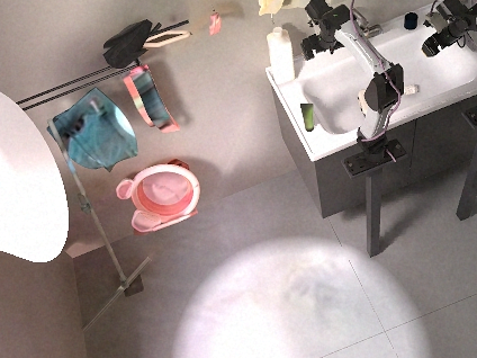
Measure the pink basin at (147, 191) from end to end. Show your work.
Actual size ≈ 30.9 cm
Opposite edges: (136, 207), (197, 179)
Apparent size = √((197 - 136)² + (207 - 179)²) = 67 px
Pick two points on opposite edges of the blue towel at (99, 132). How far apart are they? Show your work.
Actual size ≈ 25.9 cm
Opposite edges: (69, 156), (124, 114)
Apparent size = √((124 - 69)² + (156 - 114)²) = 69 px
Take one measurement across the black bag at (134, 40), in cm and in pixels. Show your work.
Actual size ≈ 18.2 cm
Opposite edges: (106, 60), (150, 30)
Apparent size = √((150 - 106)² + (60 - 30)²) = 53 px
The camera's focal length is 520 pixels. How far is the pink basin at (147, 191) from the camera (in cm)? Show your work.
Distance = focal length × actual size / apparent size = 520 × 30.9 / 67 = 239.8 cm
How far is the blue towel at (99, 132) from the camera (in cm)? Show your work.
Distance = focal length × actual size / apparent size = 520 × 25.9 / 69 = 195.2 cm
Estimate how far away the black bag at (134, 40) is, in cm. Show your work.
Distance = focal length × actual size / apparent size = 520 × 18.2 / 53 = 178.6 cm
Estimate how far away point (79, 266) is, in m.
2.723
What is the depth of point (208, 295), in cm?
249.4
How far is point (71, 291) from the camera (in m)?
2.567
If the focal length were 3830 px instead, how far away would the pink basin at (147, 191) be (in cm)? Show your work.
Distance = focal length × actual size / apparent size = 3830 × 30.9 / 67 = 1766.4 cm
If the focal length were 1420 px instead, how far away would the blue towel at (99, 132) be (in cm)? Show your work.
Distance = focal length × actual size / apparent size = 1420 × 25.9 / 69 = 533.0 cm
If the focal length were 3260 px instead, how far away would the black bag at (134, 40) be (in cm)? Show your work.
Distance = focal length × actual size / apparent size = 3260 × 18.2 / 53 = 1119.5 cm
